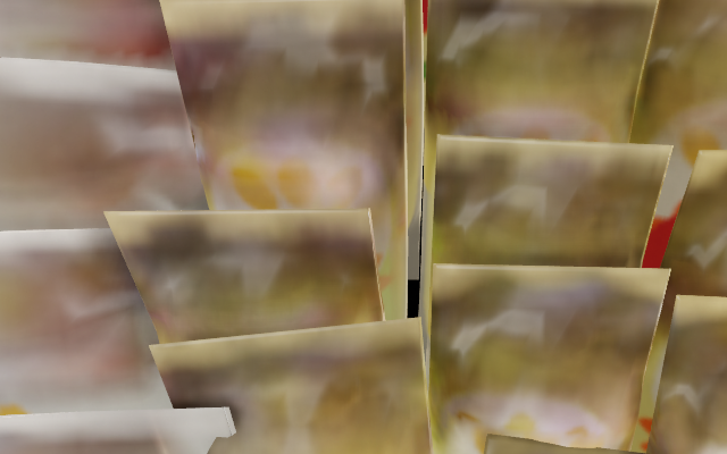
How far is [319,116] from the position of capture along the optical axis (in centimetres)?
12.4

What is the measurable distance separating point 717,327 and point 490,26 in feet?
0.202

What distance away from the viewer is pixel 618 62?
0.127 m

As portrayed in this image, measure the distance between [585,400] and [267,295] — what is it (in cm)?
5.5

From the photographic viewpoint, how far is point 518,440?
0.123m

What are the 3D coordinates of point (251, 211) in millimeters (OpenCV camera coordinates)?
(-17, -2, 111)

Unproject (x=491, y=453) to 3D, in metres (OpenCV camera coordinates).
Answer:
(0.021, 0.038, 0.123)

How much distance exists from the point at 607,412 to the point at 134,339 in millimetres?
82

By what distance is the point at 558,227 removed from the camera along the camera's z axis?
0.119 meters

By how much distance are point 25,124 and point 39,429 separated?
0.171 ft

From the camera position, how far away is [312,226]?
11.4 centimetres

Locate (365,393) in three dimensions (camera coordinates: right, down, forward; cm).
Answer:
(0.0, 2.7, 11.9)

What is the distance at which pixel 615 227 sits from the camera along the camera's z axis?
121 mm

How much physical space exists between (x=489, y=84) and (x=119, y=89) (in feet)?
0.209

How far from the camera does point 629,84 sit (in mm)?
129

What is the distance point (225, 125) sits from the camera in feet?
0.416

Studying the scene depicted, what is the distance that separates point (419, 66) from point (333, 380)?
0.068 metres

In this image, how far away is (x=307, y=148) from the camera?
0.125m
